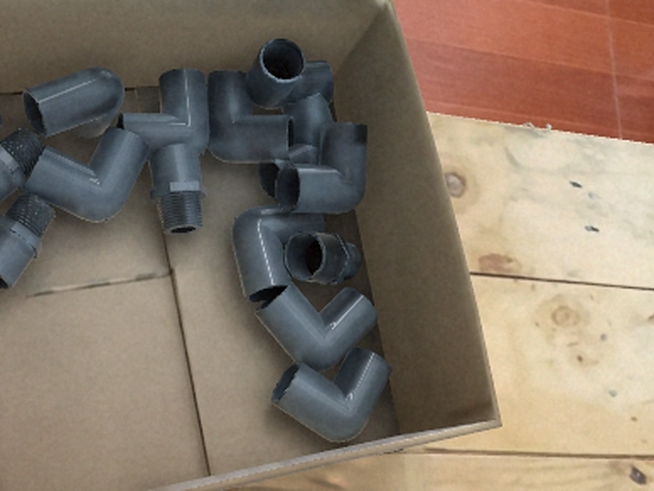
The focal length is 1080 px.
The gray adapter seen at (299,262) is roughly 0.026 meters across.
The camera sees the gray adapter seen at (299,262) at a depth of 0.561 meters.
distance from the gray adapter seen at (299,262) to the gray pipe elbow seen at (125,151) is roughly 0.106 meters
